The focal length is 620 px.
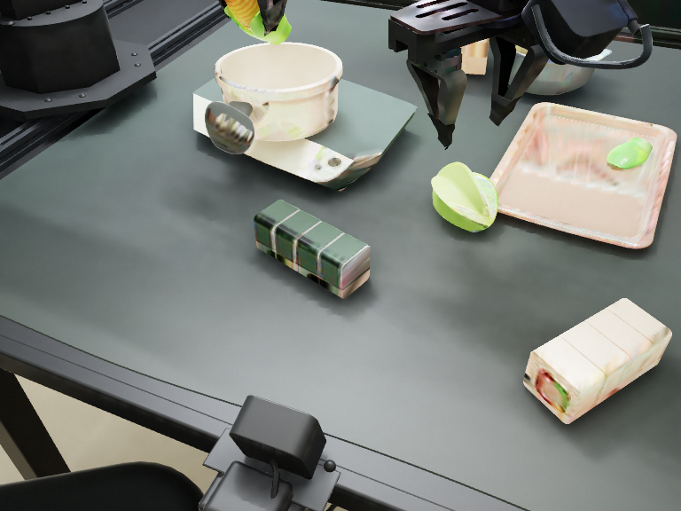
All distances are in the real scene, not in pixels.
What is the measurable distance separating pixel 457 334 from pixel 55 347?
29.8 centimetres

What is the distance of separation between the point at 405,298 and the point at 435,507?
170 millimetres

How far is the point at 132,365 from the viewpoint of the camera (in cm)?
44.6

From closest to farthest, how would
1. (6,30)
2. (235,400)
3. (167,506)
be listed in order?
(235,400), (167,506), (6,30)

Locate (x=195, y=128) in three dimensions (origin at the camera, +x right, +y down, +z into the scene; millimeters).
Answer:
(-153, -134, 658)

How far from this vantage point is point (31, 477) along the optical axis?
3.301 ft

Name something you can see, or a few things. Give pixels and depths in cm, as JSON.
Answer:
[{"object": "dark green striped block", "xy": [341, 259], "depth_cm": 47.2}, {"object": "white container", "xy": [291, 77], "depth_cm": 67.0}, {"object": "pink tray", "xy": [551, 176], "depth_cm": 61.0}, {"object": "white rectangular block", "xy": [567, 367], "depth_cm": 39.1}, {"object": "green star fruit", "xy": [455, 200], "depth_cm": 54.1}]

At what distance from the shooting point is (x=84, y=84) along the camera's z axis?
0.701 metres

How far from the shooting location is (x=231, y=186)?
0.611 metres

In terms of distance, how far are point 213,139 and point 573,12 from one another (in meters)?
0.310

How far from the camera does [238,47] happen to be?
863mm

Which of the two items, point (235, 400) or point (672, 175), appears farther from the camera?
point (672, 175)

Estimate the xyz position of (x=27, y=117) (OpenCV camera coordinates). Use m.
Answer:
(-0.333, -0.147, 0.664)

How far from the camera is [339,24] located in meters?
0.919

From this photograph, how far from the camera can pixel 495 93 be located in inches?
21.03

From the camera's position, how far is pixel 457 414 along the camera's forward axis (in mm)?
410

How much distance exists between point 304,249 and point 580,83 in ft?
1.416

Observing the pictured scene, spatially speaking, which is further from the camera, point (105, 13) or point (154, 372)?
point (105, 13)
